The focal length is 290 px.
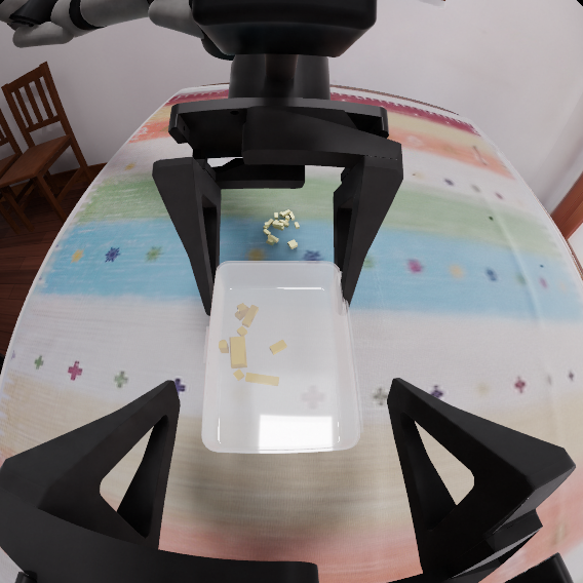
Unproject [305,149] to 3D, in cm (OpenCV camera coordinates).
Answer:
(0.6, -5.9, 10.9)

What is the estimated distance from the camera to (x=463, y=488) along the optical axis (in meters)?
0.18

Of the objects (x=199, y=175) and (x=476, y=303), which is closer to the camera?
(x=199, y=175)

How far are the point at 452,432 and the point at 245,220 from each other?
0.31 metres

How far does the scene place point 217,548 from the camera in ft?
0.51

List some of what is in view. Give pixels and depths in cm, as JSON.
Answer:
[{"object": "translucent box", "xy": [270, 307], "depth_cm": 13.4}]

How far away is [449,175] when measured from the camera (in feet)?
1.40

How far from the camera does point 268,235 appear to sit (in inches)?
12.25

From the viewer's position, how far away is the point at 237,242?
31.5 centimetres

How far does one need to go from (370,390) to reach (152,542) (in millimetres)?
207

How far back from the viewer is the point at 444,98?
45.19 inches

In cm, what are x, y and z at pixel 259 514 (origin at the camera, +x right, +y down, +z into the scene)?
(-2.5, 17.3, 17.5)

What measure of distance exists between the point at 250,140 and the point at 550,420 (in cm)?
39.0

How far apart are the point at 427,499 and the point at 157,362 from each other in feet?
0.78

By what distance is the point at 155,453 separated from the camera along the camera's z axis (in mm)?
85

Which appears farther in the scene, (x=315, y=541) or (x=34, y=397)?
(x=34, y=397)

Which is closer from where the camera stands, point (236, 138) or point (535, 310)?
point (236, 138)

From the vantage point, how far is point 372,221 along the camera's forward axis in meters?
0.12
